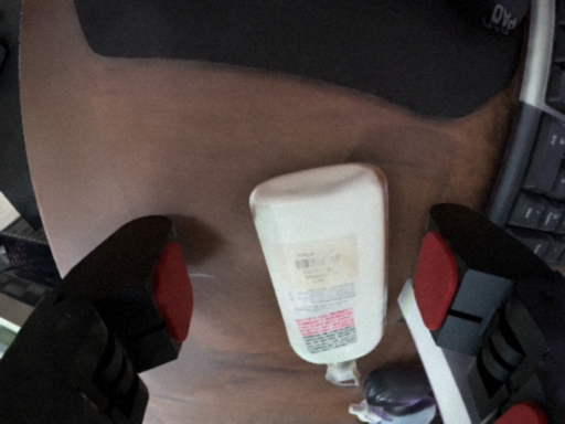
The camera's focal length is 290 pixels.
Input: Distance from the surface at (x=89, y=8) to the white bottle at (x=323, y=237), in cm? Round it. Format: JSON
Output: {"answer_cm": 13}
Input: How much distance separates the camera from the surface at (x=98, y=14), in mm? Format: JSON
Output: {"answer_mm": 79}
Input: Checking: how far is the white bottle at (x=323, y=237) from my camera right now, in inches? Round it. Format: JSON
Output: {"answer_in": 4}
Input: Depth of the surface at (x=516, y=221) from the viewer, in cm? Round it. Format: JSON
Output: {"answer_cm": 10}
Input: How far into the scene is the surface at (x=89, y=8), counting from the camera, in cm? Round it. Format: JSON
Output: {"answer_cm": 8}
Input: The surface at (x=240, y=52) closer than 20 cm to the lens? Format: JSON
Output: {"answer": true}
